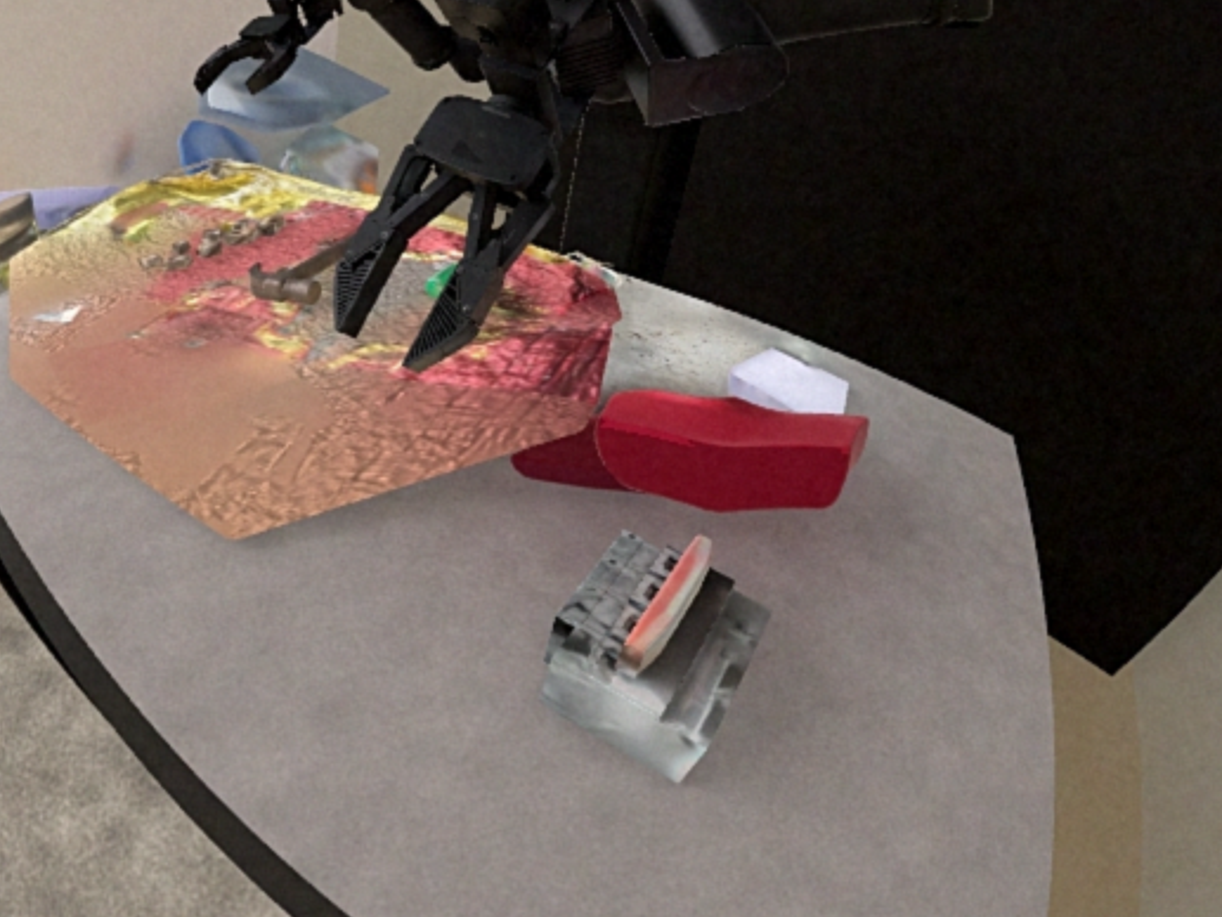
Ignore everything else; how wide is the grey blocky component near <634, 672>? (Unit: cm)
9.8 cm
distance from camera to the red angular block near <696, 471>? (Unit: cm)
40.5 cm
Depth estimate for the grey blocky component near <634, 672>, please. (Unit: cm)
28.9 cm
